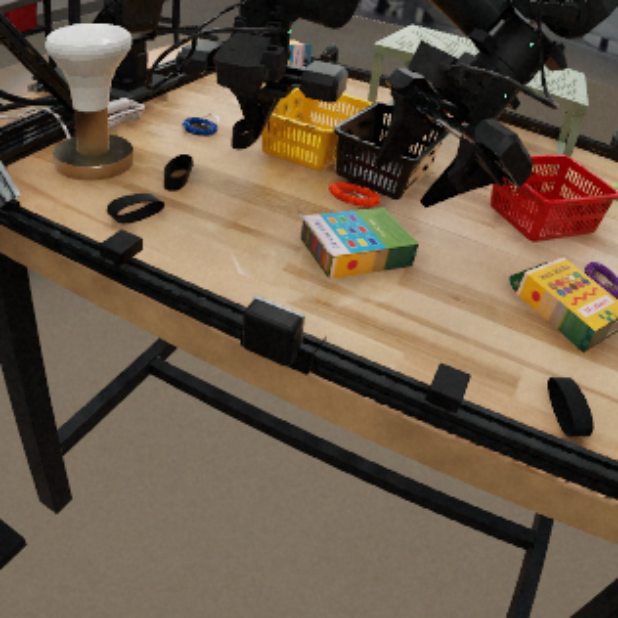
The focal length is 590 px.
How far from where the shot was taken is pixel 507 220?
0.692 meters

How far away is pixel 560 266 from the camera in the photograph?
1.890 ft

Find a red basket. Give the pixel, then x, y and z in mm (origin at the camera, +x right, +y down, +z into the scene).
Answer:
(542, 221), at (272, -92, 640)

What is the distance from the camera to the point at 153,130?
765 millimetres

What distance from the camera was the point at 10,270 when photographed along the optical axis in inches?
27.35

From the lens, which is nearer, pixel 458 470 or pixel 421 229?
pixel 458 470

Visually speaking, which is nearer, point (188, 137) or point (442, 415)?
point (442, 415)

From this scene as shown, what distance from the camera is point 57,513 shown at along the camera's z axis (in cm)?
106.1

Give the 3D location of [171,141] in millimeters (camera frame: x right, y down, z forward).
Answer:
(-181, -222, 741)

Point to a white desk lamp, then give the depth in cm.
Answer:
[90, 51], 53.7 cm

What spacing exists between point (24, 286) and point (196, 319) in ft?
1.279

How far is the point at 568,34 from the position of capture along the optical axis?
1.566ft

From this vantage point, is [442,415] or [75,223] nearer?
[442,415]

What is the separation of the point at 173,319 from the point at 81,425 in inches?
26.00

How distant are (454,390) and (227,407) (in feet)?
2.627

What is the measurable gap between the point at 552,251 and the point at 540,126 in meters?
0.419

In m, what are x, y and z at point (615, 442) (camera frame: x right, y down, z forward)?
(0.255, 0.114, 0.436)

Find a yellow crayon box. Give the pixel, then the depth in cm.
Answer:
(585,304), 53.1 cm

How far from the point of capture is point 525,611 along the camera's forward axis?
88.0 cm

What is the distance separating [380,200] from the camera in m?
0.688
